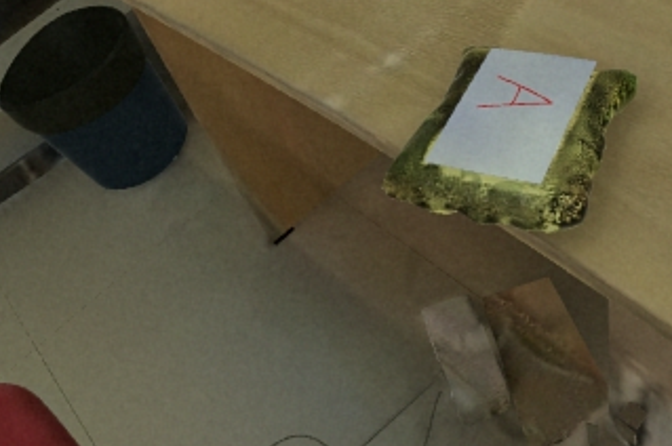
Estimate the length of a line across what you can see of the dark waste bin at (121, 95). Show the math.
Physical span ≈ 25.6 cm
Edge pixels: (53, 147), (145, 55)
Apparent span = √((145 − 53)² + (147 − 55)²) = 130 px
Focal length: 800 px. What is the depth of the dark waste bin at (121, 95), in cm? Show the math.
Depth = focal length × physical span / apparent span = 800 × 25.6 / 130 = 157.5 cm
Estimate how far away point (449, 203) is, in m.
0.309
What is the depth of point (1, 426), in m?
0.736
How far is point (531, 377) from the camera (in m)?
1.014
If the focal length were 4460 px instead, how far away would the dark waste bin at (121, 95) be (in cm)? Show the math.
Depth = focal length × physical span / apparent span = 4460 × 25.6 / 130 = 878.3 cm
